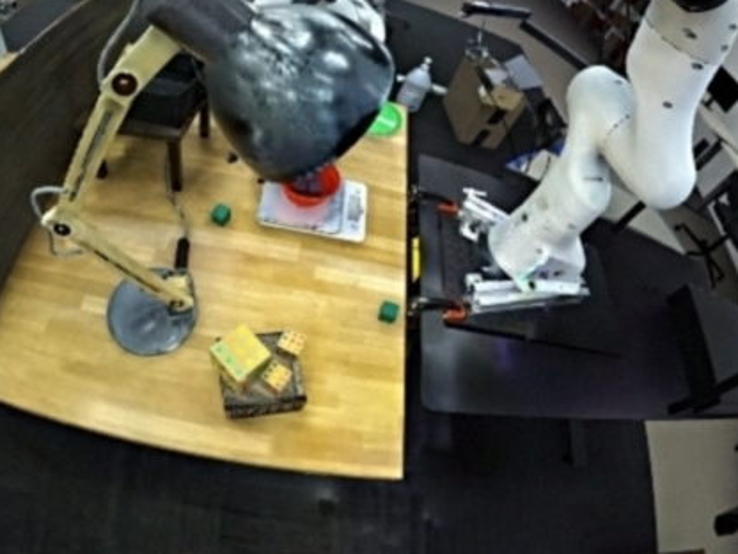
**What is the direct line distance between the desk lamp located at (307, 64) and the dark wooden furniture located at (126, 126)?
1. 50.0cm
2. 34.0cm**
1. 50.0cm

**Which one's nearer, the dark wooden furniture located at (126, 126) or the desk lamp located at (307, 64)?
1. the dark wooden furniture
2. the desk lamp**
2. the desk lamp

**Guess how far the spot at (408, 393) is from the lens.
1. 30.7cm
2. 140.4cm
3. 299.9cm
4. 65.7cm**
2. 140.4cm

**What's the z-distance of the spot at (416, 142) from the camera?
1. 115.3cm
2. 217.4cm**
2. 217.4cm

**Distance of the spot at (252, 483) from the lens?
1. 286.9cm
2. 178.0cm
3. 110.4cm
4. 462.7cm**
3. 110.4cm

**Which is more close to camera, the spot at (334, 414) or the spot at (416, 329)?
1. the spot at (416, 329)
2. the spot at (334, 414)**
2. the spot at (334, 414)

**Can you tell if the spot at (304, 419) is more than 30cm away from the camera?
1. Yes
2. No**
1. Yes

